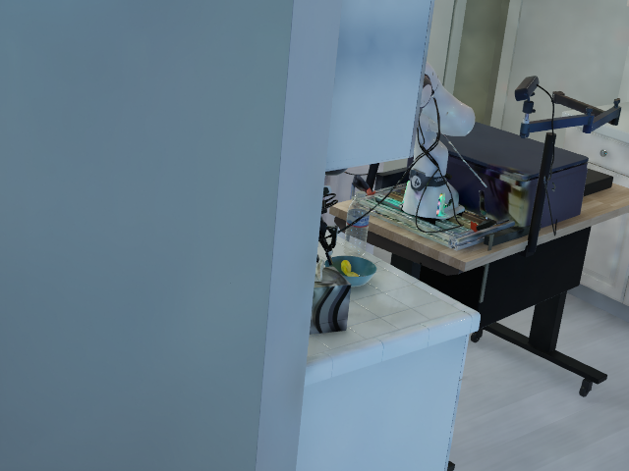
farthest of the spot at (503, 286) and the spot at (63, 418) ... The spot at (503, 286)
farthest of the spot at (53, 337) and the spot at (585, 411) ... The spot at (585, 411)
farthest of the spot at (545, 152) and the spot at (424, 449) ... The spot at (545, 152)
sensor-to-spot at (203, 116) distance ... 1.92 metres
